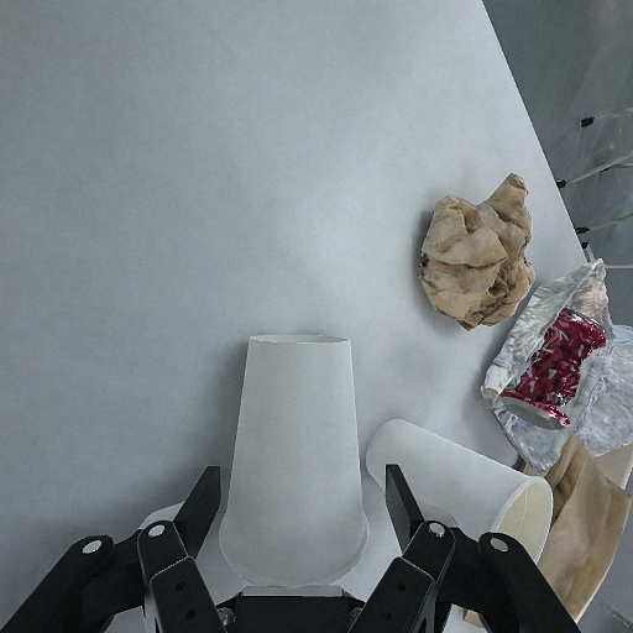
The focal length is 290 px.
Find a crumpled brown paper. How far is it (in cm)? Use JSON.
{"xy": [472, 272], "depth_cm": 20.5}
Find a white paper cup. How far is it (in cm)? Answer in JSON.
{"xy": [307, 514], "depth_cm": 12.3}
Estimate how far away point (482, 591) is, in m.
0.092
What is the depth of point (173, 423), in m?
0.156
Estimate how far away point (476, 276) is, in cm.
20.6
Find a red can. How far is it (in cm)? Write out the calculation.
Location: (532, 403)
Endpoints: (525, 421), (598, 322)
Apparent span = √((598 − 525)² + (421 − 322)²) = 123 px
Physical span ≈ 12.6 cm
Distance from the camera = focal length × physical span / apparent span = 290 × 12.6 / 123 = 29.7 cm
